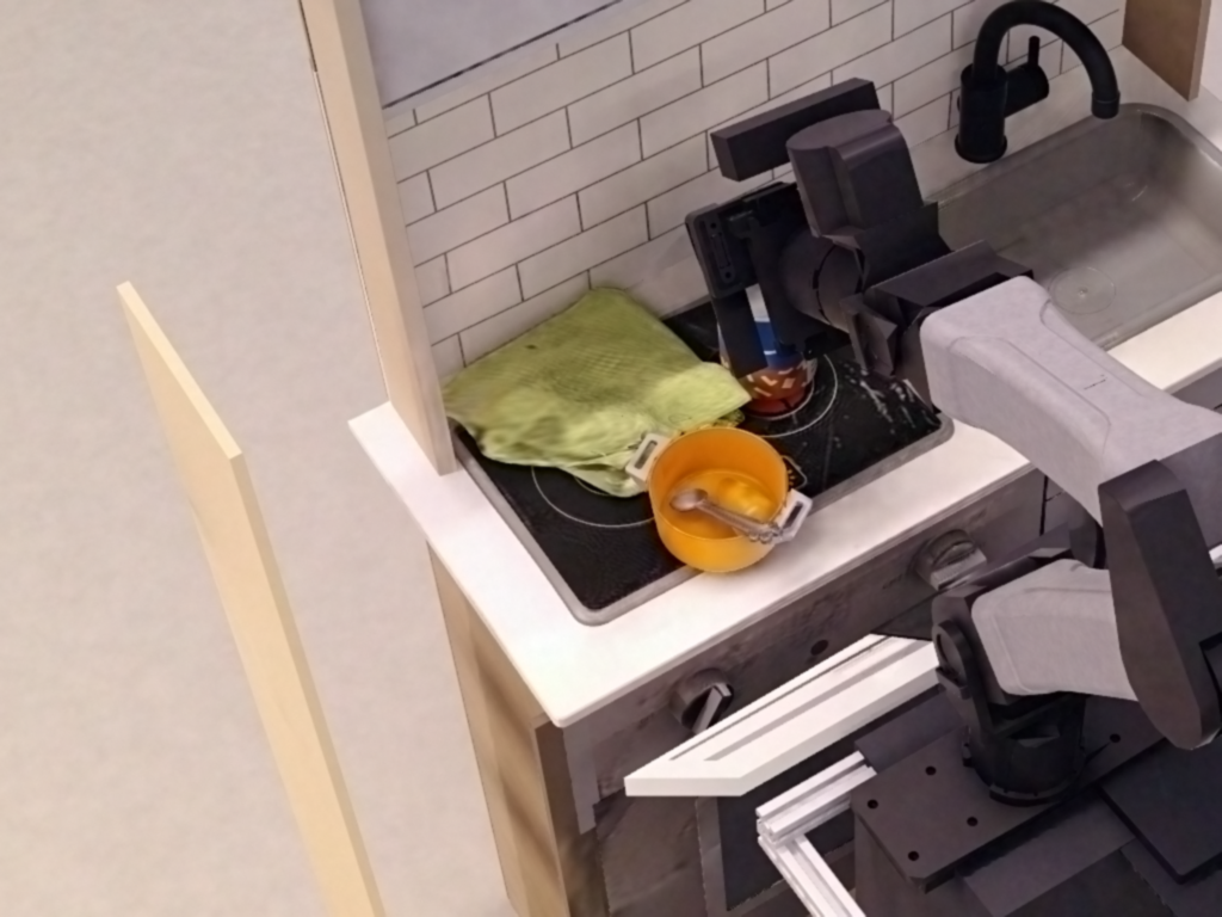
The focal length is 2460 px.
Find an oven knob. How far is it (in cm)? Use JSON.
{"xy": [687, 701], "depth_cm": 152.0}
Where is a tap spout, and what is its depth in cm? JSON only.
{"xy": [1102, 85], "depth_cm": 160.9}
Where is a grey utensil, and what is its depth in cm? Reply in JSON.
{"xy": [684, 498], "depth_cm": 154.6}
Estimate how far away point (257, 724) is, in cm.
229.9
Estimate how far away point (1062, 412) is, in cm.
111.1
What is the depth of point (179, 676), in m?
2.341
